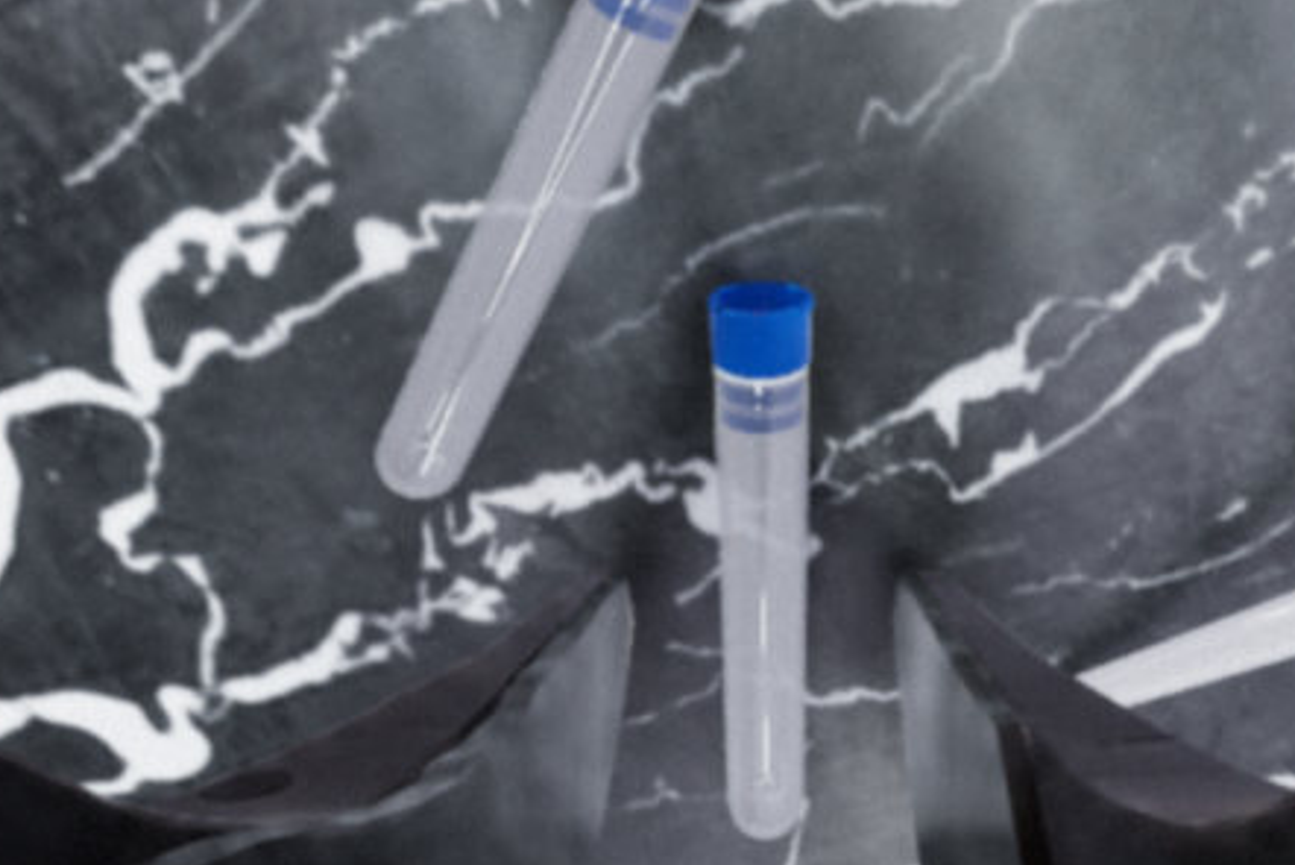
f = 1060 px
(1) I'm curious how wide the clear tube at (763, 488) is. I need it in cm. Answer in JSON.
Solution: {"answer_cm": 1.1}
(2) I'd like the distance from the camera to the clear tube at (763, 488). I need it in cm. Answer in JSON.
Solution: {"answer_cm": 13.5}
